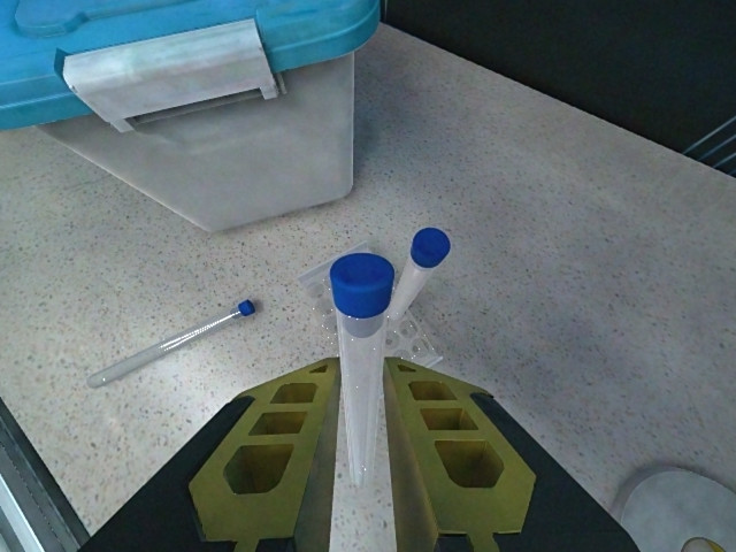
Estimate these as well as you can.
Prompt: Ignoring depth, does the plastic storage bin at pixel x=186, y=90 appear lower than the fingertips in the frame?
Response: No.

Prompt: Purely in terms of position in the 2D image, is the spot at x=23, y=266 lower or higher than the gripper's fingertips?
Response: In the 2D image, the spot at x=23, y=266 appears higher than the gripper's fingertips.

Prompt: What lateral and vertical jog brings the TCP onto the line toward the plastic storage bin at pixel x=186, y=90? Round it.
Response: Approximately 9 cm to the left and 11 cm up.

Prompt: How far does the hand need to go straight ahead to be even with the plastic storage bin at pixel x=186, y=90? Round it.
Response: Roughly 9 cm.

